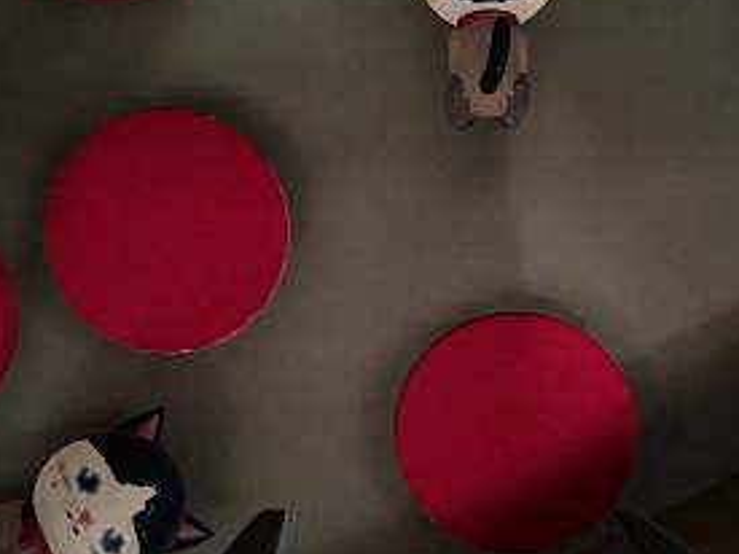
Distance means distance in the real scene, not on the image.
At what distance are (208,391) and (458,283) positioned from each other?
2.05 inches

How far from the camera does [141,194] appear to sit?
196 millimetres

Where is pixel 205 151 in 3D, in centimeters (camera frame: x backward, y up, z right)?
(-19.7, 2.3, -3.0)

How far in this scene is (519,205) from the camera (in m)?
0.20

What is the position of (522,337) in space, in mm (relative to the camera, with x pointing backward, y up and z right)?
(-195, -11, 28)

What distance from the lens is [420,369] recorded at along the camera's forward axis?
19.4 cm

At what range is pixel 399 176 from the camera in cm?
20.4

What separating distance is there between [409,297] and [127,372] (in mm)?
56

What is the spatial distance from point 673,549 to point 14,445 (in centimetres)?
14.0

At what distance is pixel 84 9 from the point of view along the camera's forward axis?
8.09 inches

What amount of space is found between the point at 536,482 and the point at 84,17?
12.2 centimetres

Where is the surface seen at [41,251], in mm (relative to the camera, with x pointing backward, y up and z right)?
(-203, 5, -63)

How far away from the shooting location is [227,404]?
0.20 m

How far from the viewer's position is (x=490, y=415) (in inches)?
7.63

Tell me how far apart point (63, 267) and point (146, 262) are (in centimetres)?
1.5

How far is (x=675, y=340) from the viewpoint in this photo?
0.663 ft

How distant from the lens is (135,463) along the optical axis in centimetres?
18.2

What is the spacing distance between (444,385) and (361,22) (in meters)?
0.07
